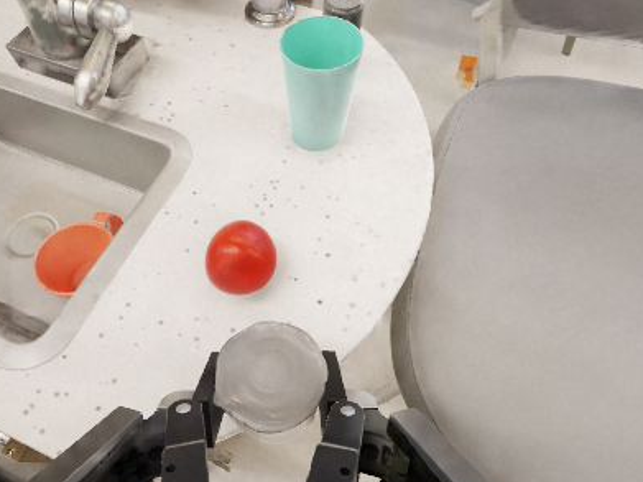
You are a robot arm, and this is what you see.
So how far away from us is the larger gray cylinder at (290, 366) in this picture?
14.5 centimetres
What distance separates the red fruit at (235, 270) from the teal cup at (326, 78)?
11.7 centimetres
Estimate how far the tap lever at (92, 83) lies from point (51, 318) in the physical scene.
16.8 centimetres
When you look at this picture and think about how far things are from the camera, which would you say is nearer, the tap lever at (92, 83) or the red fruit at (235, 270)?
the red fruit
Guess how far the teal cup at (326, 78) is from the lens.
23.2 centimetres
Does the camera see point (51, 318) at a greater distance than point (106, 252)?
yes
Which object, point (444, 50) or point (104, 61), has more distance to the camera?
point (444, 50)
